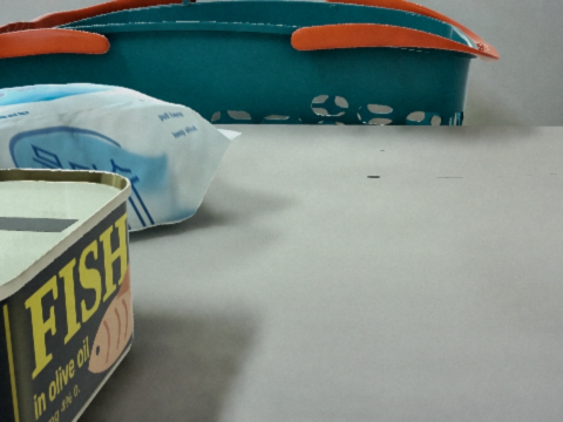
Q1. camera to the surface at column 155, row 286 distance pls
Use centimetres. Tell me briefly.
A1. I'd say 30 centimetres.

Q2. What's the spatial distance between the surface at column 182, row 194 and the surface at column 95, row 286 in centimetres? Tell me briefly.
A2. Estimated: 14 centimetres.

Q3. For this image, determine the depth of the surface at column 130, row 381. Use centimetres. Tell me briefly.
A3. Its depth is about 23 centimetres.

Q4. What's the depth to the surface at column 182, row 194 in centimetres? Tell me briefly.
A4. The depth is 35 centimetres.

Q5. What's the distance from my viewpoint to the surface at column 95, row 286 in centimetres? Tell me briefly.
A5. I'd estimate 21 centimetres.

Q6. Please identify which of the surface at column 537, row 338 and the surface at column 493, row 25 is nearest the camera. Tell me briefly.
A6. Going with the surface at column 537, row 338.

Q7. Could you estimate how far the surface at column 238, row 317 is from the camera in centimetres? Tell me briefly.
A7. Approximately 27 centimetres.

